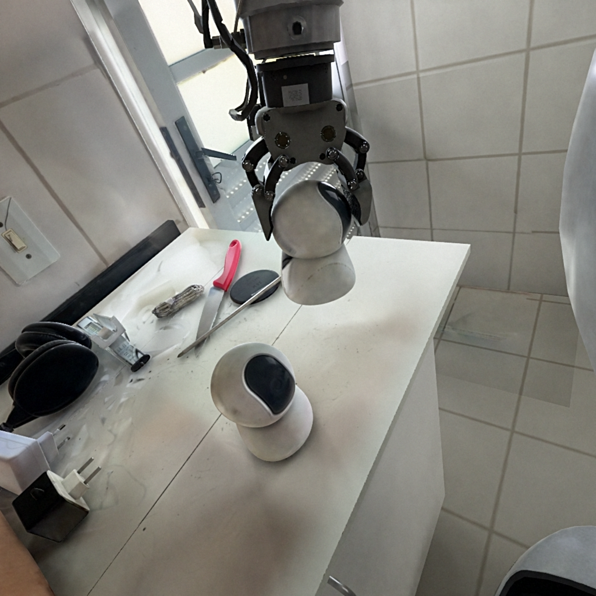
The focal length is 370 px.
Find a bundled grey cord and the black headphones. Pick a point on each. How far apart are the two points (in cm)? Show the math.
Bundled grey cord: pixel (191, 295), depth ≈ 62.8 cm
Black headphones: pixel (48, 347), depth ≈ 51.1 cm
Difference in the image plane ≈ 17.9 cm
Depth difference = 62.8 - 51.1 = 11.7 cm
Distance = √(difference in the image plane² + depth difference²) = √(17.9² + 11.7²) = 21.4 cm
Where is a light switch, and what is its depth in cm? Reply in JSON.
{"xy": [45, 253], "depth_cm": 66.4}
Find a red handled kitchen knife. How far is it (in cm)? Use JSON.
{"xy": [224, 279], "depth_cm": 63.7}
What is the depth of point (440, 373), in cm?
147.9
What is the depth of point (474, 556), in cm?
102.2
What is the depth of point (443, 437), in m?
1.286
